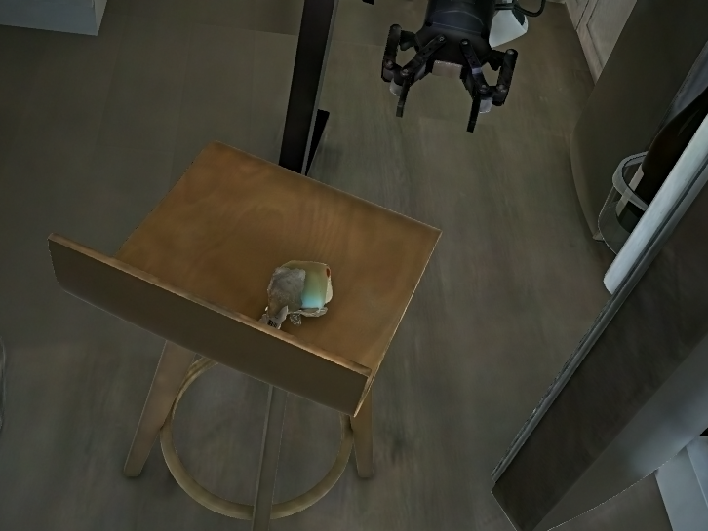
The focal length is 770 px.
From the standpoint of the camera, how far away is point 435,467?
147.6 cm

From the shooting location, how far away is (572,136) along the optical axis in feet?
6.94

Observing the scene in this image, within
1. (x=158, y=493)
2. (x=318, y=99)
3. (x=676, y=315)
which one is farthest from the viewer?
(x=318, y=99)

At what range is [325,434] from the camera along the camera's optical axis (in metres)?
1.48

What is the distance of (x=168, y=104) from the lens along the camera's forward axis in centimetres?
202.2

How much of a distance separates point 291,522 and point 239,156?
2.208ft

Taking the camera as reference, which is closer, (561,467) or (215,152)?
(215,152)

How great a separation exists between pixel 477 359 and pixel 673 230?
31.80 inches

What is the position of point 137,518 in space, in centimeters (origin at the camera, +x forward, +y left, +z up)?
(131.8, 36.9, -43.3)

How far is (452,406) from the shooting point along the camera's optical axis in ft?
5.16

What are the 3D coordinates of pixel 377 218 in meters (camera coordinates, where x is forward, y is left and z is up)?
(1.033, -0.032, 0.063)

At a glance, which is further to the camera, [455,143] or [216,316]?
[455,143]

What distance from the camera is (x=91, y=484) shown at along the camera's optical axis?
1342mm

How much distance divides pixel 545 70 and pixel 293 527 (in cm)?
169.2

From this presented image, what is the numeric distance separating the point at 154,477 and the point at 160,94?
1079mm

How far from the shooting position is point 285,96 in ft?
6.98

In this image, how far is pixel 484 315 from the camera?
5.719 ft
